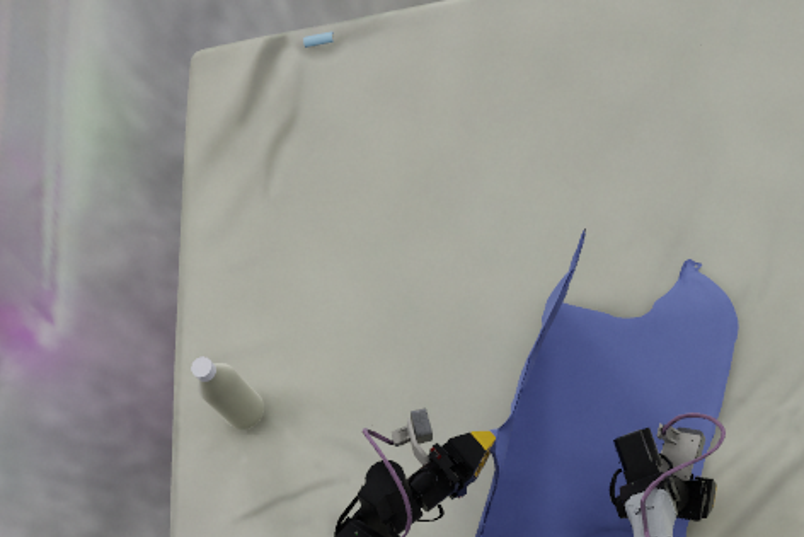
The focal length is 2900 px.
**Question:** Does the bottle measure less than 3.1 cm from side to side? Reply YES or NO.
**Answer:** NO.

